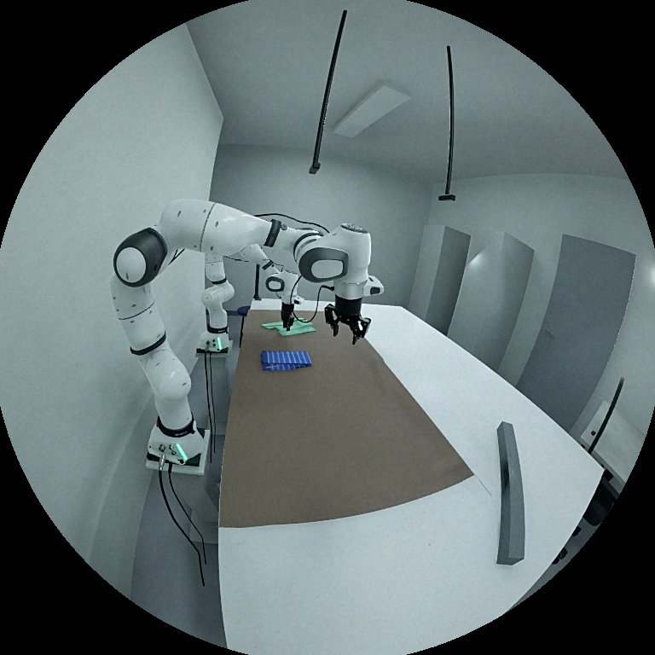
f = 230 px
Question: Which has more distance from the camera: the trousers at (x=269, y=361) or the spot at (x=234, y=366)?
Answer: the spot at (x=234, y=366)

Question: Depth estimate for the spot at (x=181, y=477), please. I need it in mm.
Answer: Roughly 630 mm.

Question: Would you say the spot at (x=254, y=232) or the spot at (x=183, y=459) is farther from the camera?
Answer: Looks like the spot at (x=183, y=459).

